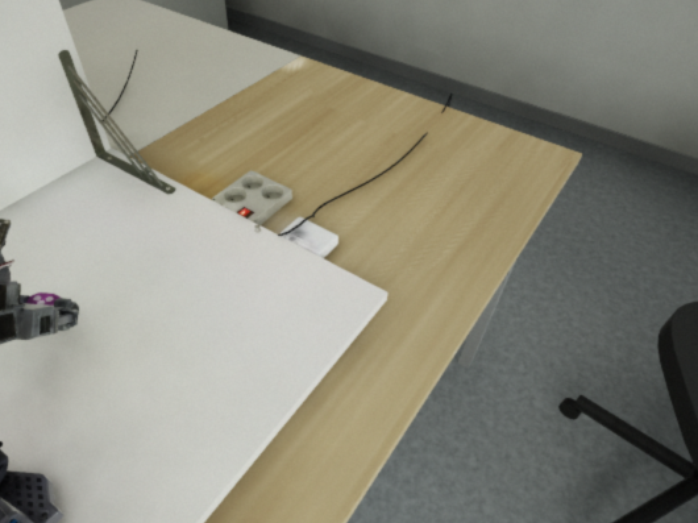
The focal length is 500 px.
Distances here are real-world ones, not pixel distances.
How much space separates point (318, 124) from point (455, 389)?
86.7 centimetres

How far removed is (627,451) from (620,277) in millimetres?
679

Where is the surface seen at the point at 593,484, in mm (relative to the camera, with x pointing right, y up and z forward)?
(630, -576, 1304)

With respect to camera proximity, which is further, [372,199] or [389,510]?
[389,510]

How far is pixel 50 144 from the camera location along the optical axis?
826mm

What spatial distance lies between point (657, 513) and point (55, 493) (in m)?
1.247

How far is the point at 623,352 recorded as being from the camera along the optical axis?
160.0 cm

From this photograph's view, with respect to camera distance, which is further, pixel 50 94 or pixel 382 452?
pixel 50 94

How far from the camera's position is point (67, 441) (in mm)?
542

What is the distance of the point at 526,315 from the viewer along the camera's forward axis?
1.683 metres

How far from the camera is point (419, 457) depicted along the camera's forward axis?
132.4 cm

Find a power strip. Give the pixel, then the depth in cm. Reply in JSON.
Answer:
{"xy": [242, 196], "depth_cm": 87.2}

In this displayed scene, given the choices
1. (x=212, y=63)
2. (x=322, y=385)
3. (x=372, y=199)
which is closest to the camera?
(x=322, y=385)

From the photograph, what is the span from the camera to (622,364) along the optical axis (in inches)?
61.77

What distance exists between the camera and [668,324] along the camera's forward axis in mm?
1081

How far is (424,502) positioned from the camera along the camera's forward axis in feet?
4.084

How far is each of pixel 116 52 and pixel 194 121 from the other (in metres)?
0.400

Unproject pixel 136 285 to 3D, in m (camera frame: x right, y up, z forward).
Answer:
(-0.304, -0.034, 0.705)
